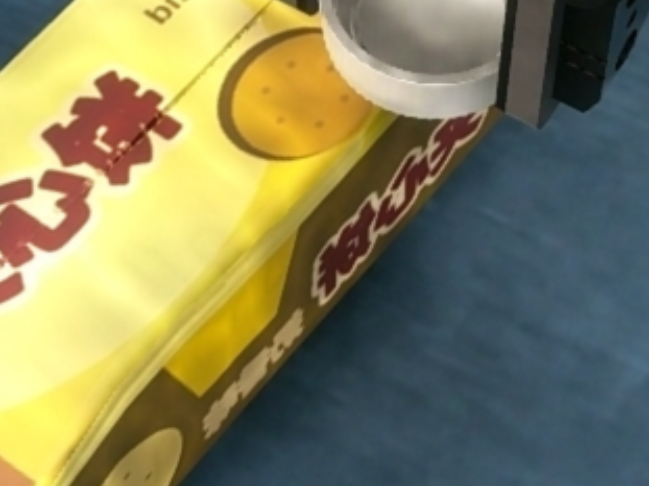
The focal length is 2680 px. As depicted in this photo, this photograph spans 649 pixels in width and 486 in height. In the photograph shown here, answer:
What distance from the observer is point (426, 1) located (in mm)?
382

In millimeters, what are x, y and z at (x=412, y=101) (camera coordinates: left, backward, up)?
(-12, -370, 20)

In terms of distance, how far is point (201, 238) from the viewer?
1.282 feet

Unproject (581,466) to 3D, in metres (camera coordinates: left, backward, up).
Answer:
(-0.041, -0.425, -0.036)

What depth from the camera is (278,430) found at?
0.43 metres

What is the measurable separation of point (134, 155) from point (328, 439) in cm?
6.0

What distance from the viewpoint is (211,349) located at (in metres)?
0.40

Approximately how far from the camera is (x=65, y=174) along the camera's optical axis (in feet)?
1.31

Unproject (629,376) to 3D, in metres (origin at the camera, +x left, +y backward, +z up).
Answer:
(-0.049, -0.433, -0.022)

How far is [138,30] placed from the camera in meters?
0.41

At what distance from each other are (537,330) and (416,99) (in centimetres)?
7.9

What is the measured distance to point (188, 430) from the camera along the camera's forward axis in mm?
411

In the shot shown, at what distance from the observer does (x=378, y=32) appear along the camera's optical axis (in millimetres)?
380

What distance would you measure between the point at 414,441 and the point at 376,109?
0.190 feet

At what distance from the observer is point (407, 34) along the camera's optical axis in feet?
1.25

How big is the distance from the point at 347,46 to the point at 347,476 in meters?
0.09

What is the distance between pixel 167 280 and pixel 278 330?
0.04m
